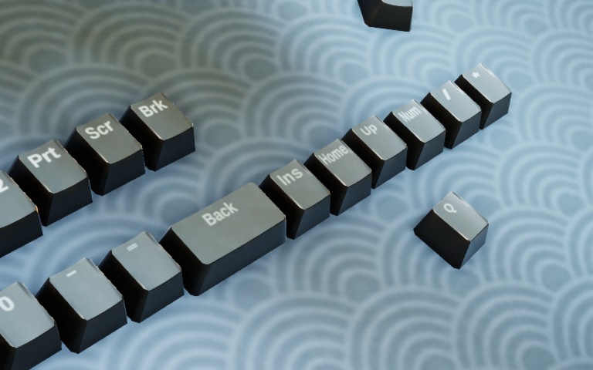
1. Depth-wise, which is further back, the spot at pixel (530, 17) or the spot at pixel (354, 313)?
the spot at pixel (530, 17)
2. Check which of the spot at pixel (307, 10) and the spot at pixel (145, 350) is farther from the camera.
the spot at pixel (307, 10)
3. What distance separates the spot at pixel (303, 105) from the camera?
36.1 centimeters
